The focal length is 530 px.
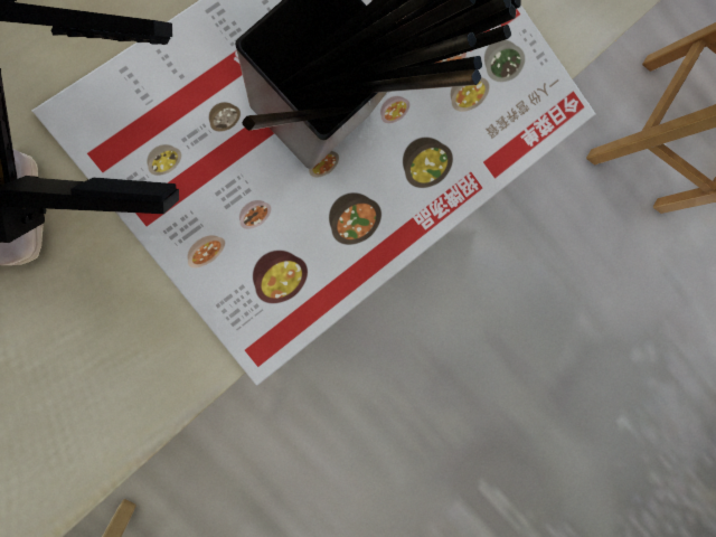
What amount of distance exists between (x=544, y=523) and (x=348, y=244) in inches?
45.74

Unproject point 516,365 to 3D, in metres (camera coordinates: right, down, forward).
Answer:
(0.391, 0.239, 1.315)

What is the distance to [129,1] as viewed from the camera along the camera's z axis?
1.518 ft

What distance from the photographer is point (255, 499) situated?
3.976 feet

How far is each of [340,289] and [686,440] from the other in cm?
132.6

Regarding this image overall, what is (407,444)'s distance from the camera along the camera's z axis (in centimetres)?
127.0

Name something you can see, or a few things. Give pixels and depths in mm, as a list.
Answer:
- stool (702,195): 1215 mm
- chopstick (414,5): 324 mm

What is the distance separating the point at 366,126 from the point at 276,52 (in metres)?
0.11

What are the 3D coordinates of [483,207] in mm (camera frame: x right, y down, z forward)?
(307, -149, 1301)

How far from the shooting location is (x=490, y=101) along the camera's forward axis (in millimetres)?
515

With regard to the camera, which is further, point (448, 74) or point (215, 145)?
point (215, 145)

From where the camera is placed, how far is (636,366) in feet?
4.49

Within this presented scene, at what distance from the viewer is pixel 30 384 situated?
1.476 ft

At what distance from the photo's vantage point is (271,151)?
1.578 ft

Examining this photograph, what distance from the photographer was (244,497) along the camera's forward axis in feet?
3.96

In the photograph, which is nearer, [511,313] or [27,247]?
[27,247]

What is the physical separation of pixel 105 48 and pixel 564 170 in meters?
1.15

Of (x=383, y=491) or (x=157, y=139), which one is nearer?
(x=157, y=139)
